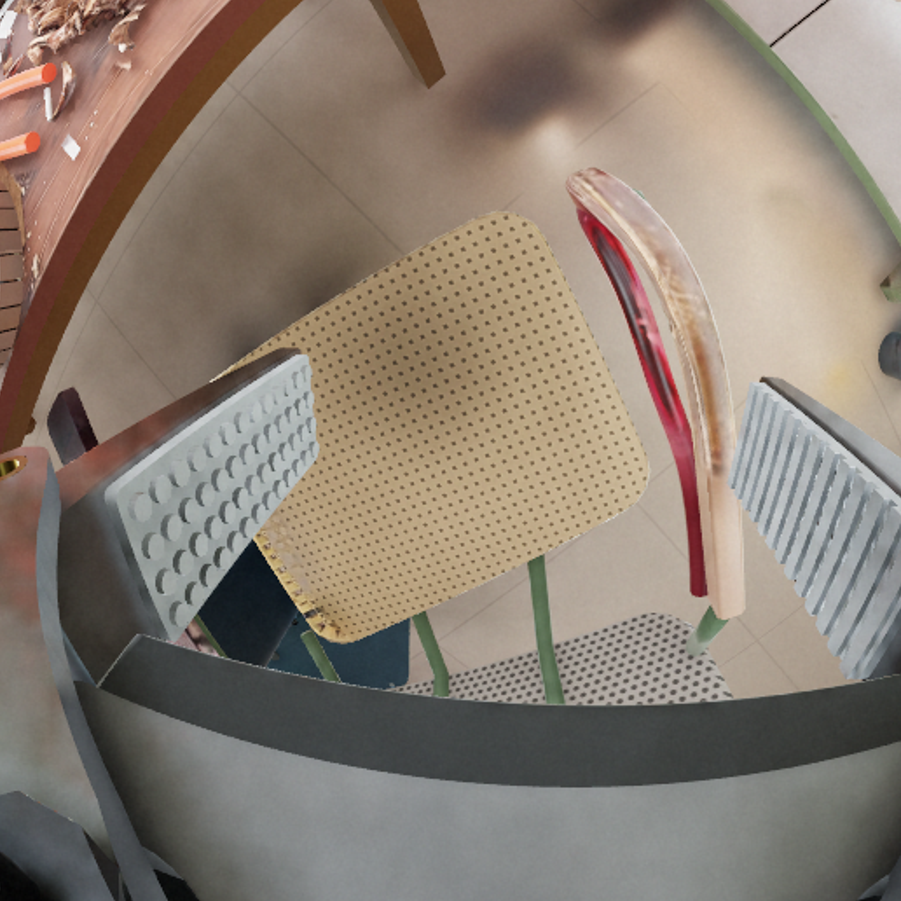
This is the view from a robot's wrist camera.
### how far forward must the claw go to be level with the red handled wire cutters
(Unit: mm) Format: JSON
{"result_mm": 82}

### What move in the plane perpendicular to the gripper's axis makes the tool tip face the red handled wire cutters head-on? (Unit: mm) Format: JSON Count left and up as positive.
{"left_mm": 277, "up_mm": 117}

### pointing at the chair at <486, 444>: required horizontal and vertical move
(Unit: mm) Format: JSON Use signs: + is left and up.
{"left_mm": 41, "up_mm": -173}

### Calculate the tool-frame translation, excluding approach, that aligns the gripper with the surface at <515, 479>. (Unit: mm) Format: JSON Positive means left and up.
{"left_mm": 11, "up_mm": -210}

